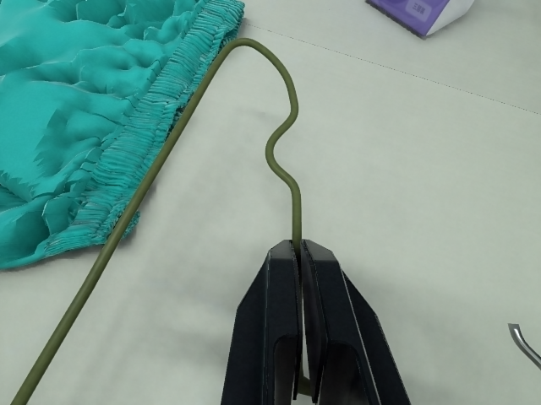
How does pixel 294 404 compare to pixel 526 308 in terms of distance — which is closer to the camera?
pixel 294 404

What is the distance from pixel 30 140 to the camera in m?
0.155

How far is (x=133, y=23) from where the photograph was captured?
9.21 inches

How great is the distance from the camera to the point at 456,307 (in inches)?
6.27

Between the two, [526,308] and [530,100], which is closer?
[526,308]

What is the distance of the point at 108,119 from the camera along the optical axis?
0.594 ft

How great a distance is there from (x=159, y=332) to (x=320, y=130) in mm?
182

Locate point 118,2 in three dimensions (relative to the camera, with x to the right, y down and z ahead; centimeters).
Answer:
(-14.7, -19.4, 24.9)

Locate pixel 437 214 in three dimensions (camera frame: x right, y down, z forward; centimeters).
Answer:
(12.2, 0.9, 18.8)

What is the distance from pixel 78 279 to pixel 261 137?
151mm

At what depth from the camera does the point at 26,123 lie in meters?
0.157

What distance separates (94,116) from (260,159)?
4.59 inches

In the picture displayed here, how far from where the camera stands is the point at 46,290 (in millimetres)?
142

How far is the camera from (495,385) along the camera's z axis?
0.467ft

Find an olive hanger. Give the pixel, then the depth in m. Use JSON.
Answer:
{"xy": [111, 247], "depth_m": 0.104}

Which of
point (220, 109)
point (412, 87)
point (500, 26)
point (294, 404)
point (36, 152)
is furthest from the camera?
point (500, 26)

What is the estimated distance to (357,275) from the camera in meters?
0.162

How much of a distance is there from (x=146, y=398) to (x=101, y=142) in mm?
155
